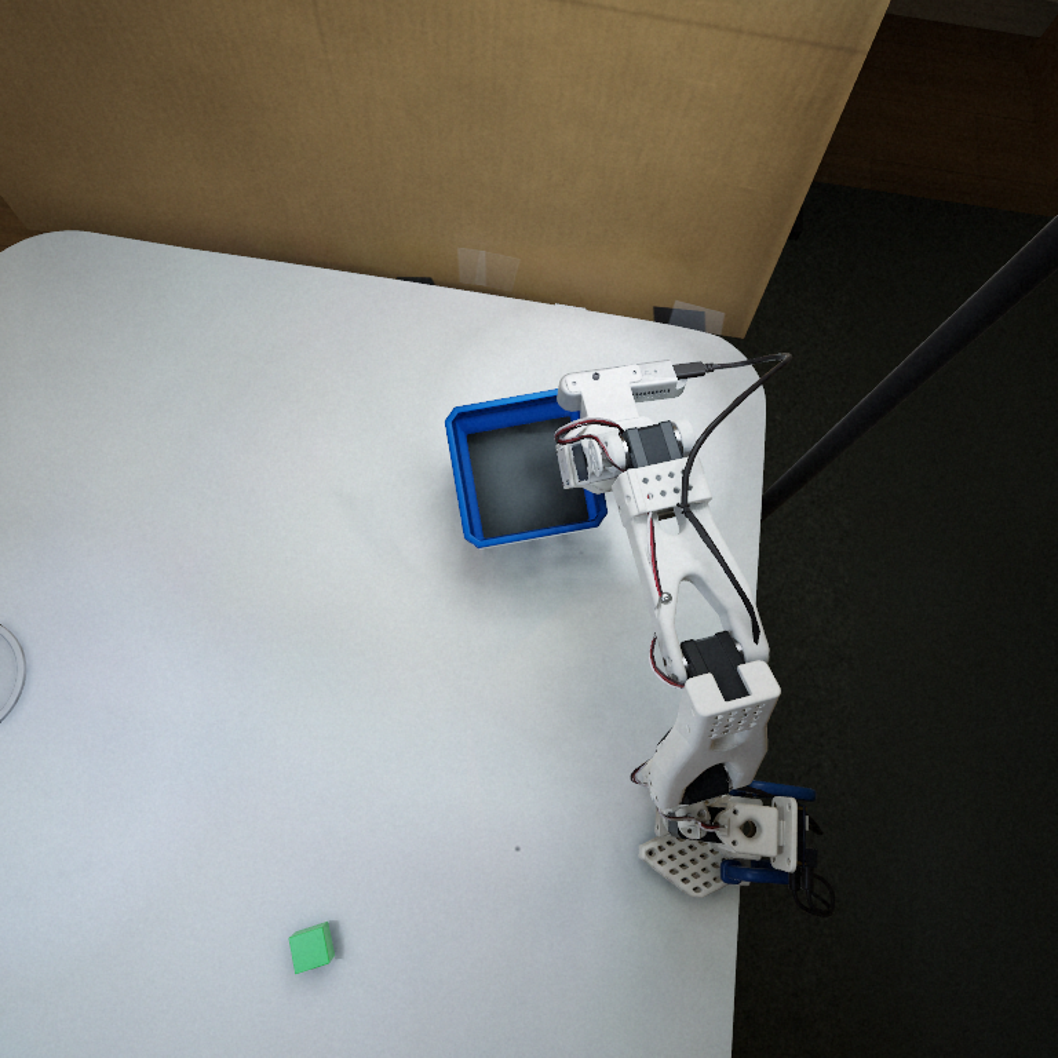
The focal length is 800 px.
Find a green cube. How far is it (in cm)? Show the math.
Location: (306, 958)
Edge pixels: (292, 953), (331, 941)
Span in pixels = √((331 - 292)² + (953 - 941)²) = 41 px
True span ≈ 2.9 cm
Distance from the camera = focal length · true span / span in pixels = 800 · 2.9 / 41 = 56.6 cm
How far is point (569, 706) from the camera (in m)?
0.667
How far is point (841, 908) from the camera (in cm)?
132.6
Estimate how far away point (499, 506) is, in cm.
66.9
